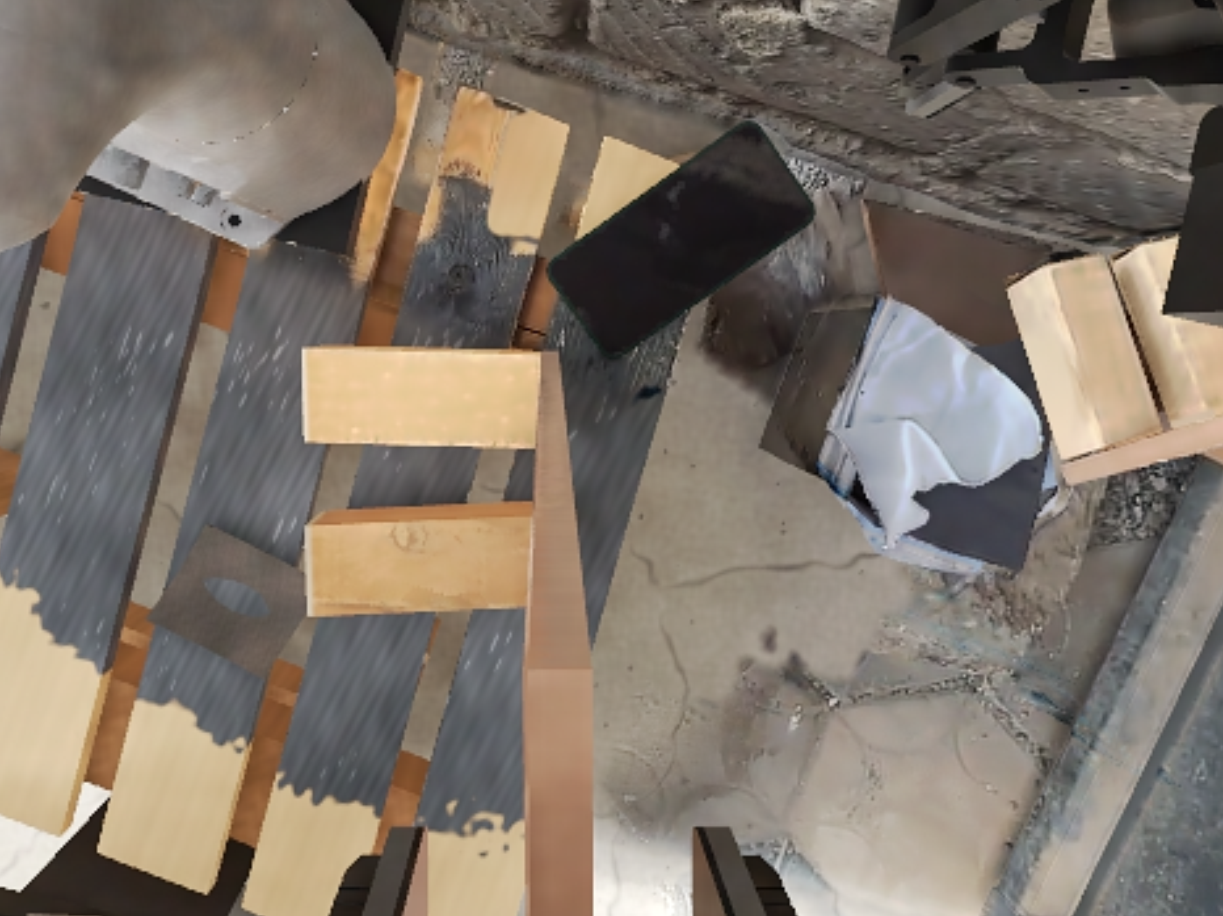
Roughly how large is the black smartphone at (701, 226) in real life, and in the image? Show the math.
True size ~ 16.9 cm
Edges: (575, 316), (787, 165)
Apparent size = sqrt((787 - 575)**2 + (316 - 165)**2) = 260 px
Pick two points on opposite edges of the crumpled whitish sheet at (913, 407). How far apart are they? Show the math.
True size ~ 15.0 cm
Edges: (868, 336), (962, 485)
Apparent size = sqrt((962 - 868)**2 + (485 - 336)**2) = 176 px
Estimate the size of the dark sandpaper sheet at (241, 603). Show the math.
True size ~ 8.8 cm
Edges: (178, 572), (293, 629)
Apparent size = sqrt((293 - 178)**2 + (629 - 572)**2) = 128 px
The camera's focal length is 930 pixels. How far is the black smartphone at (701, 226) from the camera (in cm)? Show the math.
Distance from the camera = focal length * true size / apparent size = 930 * 16.9 / 260 = 60.4 cm
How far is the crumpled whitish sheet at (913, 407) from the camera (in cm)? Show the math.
Distance from the camera = focal length * true size / apparent size = 930 * 15.0 / 176 = 79.3 cm
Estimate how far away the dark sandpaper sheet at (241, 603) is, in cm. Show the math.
Distance from the camera = focal length * true size / apparent size = 930 * 8.8 / 128 = 63.9 cm
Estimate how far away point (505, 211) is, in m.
0.618
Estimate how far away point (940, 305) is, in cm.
100.4
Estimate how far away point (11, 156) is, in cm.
23.8
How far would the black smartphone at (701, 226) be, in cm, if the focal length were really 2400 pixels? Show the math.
Distance from the camera = focal length * true size / apparent size = 2400 * 16.9 / 260 = 156.0 cm
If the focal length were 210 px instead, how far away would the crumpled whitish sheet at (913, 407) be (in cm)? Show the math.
Distance from the camera = focal length * true size / apparent size = 210 * 15.0 / 176 = 17.9 cm
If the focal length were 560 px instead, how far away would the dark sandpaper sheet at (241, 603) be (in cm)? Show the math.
Distance from the camera = focal length * true size / apparent size = 560 * 8.8 / 128 = 38.5 cm
